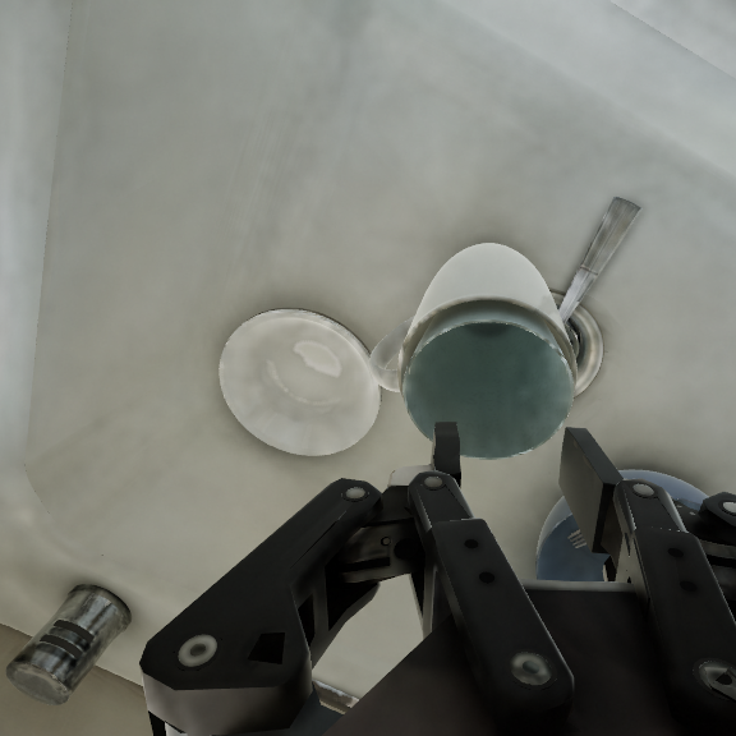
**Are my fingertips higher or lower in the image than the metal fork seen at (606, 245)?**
Lower.

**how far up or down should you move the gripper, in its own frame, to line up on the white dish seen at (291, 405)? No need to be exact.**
9 centimeters down.

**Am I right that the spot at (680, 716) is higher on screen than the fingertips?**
No.

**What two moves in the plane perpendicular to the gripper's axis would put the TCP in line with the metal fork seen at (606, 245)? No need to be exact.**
10 centimeters right, 5 centimeters up.

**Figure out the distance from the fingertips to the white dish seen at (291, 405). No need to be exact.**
About 33 centimeters.

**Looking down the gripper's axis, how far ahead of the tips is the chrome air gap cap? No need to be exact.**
About 8 centimeters.

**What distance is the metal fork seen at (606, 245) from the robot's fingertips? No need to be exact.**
About 26 centimeters.

